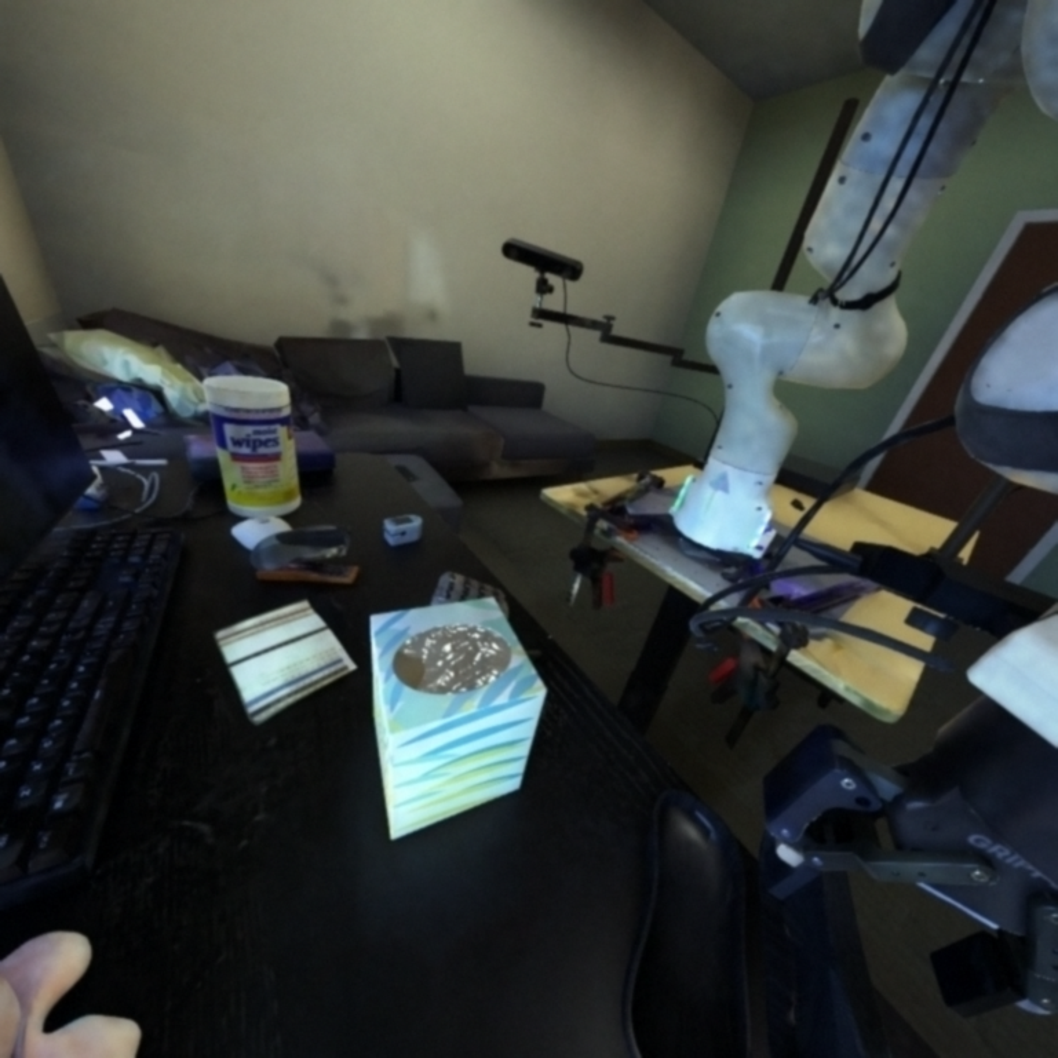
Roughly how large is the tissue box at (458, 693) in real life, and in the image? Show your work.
Actual size ≈ 16.6 cm
Edge pixels: (446, 603), (474, 805)
Apparent size = √((474 - 446)² + (805 - 603)²) = 204 px
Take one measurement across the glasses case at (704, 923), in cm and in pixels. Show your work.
Actual size ≈ 7.4 cm
Edge pixels: (638, 923), (745, 923)
Apparent size = 745 - 638 = 107 px
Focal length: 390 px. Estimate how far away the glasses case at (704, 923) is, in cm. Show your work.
Depth = focal length × actual size / apparent size = 390 × 7.4 / 107 = 27.0 cm
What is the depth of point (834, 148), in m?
0.909
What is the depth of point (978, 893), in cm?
16.1
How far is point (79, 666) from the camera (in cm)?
34.7
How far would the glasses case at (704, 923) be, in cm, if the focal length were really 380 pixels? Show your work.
Depth = focal length × actual size / apparent size = 380 × 7.4 / 107 = 26.3 cm
